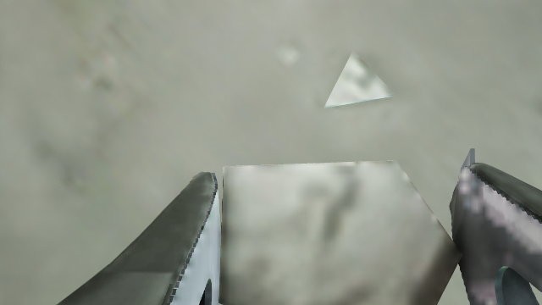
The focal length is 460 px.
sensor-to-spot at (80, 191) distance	159 mm.
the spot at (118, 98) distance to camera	161 mm.
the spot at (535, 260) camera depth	61 mm.
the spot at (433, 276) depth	81 mm.
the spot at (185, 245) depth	55 mm.
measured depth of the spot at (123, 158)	159 mm.
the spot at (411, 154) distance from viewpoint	156 mm.
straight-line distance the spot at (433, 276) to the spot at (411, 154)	81 mm.
